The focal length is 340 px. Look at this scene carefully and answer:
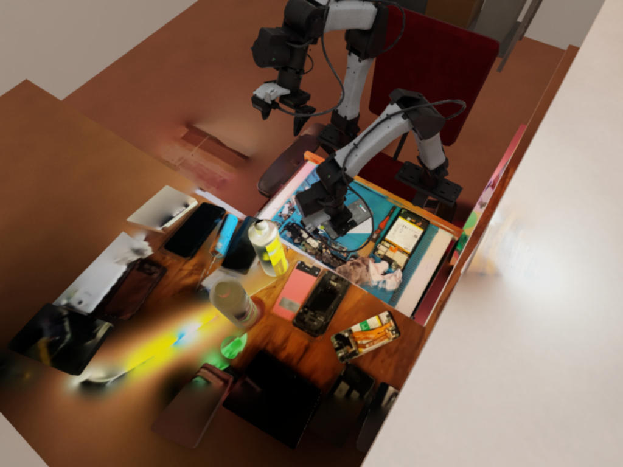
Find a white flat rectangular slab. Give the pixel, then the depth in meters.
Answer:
(81,294), 0.917 meters

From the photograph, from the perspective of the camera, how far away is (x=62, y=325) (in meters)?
0.86

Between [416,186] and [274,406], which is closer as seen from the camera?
[274,406]

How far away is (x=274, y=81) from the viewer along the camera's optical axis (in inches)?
33.42

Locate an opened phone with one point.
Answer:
[412,227]

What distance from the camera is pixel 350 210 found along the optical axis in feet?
3.63

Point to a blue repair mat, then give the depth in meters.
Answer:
[431, 232], 1.075 meters

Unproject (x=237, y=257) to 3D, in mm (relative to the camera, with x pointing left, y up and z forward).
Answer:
(203, -66, 943)

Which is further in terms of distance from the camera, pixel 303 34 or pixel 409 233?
pixel 409 233

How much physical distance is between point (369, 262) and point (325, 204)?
0.871ft

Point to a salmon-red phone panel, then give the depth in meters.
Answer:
(297,295), 0.893 meters

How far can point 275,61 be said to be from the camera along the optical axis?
0.72 m

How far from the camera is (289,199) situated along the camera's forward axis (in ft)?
3.77

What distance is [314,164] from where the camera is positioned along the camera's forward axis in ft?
3.99

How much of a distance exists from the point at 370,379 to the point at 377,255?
1.236 feet

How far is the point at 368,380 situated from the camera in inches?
30.51

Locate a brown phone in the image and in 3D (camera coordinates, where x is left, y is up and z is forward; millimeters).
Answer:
(123,303), at (491, -182, 895)

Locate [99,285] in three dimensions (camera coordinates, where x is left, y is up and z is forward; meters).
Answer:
(0.572, -0.140, 0.926)

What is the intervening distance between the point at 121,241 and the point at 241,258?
35.8cm

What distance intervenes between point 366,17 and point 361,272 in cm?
66.0

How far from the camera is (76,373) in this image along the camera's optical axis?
812mm
